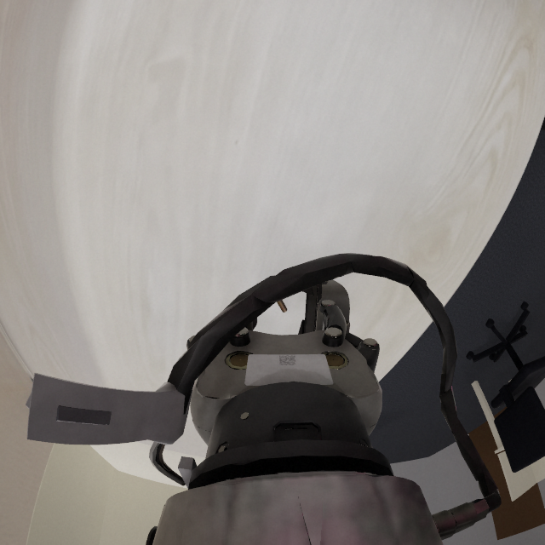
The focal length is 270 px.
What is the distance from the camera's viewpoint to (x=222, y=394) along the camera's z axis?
0.282 feet

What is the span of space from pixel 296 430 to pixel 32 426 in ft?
0.20

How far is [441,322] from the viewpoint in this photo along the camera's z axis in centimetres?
8.0

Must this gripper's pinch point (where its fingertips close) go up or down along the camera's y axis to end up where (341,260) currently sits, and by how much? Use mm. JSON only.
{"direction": "up", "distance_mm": 27}

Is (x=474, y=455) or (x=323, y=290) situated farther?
(x=323, y=290)

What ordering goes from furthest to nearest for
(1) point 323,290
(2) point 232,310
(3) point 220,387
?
(1) point 323,290 > (3) point 220,387 > (2) point 232,310

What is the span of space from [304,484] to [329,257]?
51mm

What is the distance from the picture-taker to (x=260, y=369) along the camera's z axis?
10.0cm

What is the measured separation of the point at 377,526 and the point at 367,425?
64 mm

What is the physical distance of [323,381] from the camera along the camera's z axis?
9.3 centimetres

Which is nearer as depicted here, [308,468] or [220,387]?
[308,468]

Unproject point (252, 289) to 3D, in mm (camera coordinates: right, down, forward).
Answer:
(-4, 4, 57)

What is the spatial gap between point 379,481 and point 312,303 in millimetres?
136

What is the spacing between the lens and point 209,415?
85 mm

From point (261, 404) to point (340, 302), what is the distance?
9.9 centimetres

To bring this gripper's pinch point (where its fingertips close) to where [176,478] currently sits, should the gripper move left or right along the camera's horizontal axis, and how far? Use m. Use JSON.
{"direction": "left", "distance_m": 0.033}

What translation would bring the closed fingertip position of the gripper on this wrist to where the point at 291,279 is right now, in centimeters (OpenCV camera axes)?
(0.0, -2.2, -15.0)

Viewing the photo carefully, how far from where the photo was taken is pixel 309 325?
181 mm

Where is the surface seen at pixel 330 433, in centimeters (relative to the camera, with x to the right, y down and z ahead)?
(1.5, 4.2, 6.0)

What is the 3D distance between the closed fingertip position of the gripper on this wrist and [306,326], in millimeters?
32

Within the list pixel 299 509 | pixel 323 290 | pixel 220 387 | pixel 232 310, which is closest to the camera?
pixel 299 509

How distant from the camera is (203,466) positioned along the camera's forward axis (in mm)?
54

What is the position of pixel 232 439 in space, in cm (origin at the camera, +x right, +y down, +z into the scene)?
(-1.1, 4.6, 6.2)

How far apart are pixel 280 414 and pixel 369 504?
0.04 metres

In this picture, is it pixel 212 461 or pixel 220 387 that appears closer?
pixel 212 461

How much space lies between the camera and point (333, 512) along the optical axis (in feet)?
0.10

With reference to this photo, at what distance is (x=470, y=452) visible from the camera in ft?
0.21
